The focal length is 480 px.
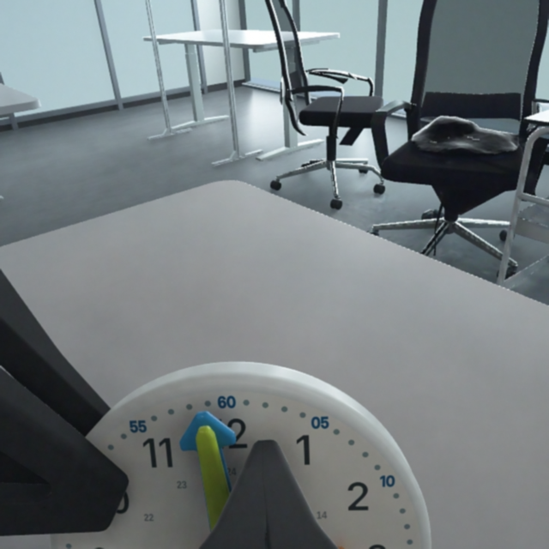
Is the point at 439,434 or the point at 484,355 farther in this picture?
the point at 484,355

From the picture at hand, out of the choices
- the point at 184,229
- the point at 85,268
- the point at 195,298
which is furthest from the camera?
the point at 184,229

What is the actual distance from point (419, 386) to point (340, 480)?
28.4 cm

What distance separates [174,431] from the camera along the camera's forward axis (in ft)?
0.356

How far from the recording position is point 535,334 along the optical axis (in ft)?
1.379

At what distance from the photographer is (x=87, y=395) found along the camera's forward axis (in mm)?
120

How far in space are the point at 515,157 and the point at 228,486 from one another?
1.846 m

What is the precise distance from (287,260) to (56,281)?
0.266 meters

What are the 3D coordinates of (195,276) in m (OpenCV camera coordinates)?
(-0.089, 0.002, 0.539)

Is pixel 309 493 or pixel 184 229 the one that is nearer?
pixel 309 493

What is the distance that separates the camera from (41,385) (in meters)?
0.119

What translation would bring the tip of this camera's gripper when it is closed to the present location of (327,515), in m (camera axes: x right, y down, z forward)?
(0.014, 0.015, 0.006)

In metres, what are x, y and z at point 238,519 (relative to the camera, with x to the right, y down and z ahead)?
(-0.005, 0.036, 0.071)

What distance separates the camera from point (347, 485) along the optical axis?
110 millimetres

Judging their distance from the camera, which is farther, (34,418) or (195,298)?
(195,298)

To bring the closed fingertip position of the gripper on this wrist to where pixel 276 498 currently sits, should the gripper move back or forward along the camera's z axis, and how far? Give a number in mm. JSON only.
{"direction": "back", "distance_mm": 29}

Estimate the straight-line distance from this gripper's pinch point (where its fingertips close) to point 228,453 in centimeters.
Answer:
0.9

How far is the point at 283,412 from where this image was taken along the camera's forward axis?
0.350 feet

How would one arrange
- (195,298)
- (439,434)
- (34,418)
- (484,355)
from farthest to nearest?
(195,298) → (484,355) → (439,434) → (34,418)

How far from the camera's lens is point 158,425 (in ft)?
0.356

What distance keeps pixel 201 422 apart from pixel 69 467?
3.2cm

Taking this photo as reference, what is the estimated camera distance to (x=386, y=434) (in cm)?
11.3

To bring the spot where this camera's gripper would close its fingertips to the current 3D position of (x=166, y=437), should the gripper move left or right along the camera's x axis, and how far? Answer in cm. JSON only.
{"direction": "left", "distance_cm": 2.3}

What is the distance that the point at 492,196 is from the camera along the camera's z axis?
1702mm

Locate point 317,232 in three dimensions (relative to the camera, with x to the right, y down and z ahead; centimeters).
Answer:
(5.6, -5.5, 62.0)

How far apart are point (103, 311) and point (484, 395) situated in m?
0.359

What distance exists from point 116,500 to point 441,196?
1.838m
